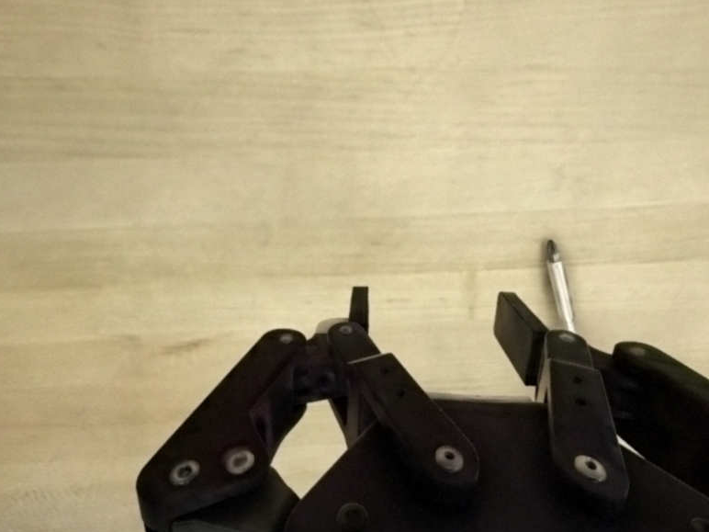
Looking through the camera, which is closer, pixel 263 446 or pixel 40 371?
pixel 263 446

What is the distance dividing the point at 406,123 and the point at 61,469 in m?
0.405

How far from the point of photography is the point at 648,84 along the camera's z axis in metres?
0.186

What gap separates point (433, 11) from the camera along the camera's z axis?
16.7 centimetres

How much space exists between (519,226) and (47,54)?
276mm

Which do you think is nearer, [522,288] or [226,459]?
[226,459]

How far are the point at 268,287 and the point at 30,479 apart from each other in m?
0.297

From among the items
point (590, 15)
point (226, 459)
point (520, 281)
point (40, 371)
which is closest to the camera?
point (226, 459)

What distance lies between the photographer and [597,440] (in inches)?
2.91

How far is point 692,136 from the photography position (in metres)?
0.201

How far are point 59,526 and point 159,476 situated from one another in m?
0.445

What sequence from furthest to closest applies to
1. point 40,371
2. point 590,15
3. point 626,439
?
point 40,371 → point 590,15 → point 626,439

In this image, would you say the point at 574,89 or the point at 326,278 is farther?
the point at 326,278

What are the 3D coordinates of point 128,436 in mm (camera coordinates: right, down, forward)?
(-186, 138, 317)

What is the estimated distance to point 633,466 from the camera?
0.249ft

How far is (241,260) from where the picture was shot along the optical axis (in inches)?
9.27

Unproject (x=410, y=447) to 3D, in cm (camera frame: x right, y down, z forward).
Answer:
(1.1, 3.4, 7.2)

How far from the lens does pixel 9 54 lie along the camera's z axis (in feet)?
0.567

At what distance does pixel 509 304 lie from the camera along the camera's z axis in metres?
0.148

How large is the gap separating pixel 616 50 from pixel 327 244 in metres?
0.193

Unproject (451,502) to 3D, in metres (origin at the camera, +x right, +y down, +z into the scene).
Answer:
(0.017, 0.040, 0.066)

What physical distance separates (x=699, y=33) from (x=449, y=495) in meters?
0.255

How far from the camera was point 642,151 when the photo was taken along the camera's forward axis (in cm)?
20.5
